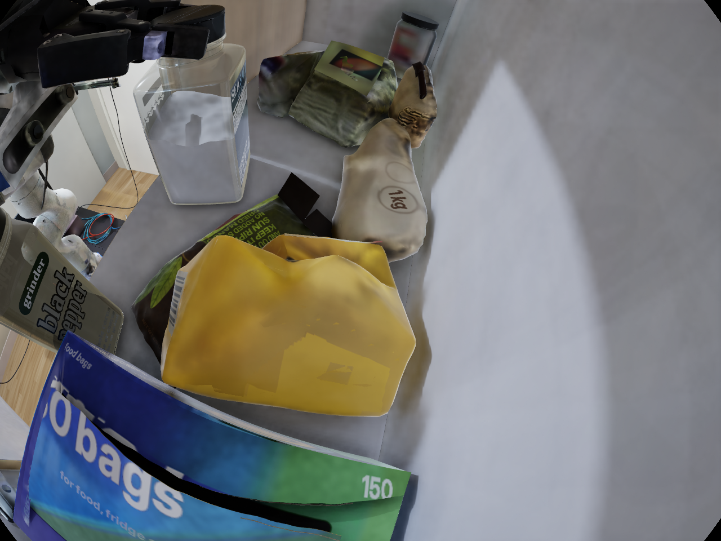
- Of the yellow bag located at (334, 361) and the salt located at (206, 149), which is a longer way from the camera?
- The salt
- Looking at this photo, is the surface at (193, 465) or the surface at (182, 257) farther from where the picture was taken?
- The surface at (182, 257)
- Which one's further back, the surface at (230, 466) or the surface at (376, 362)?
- The surface at (376, 362)
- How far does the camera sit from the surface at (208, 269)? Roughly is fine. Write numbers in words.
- Eleven centimetres
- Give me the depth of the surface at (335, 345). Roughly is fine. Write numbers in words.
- Thirteen centimetres
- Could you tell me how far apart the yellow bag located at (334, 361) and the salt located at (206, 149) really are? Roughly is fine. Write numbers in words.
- Eighteen centimetres
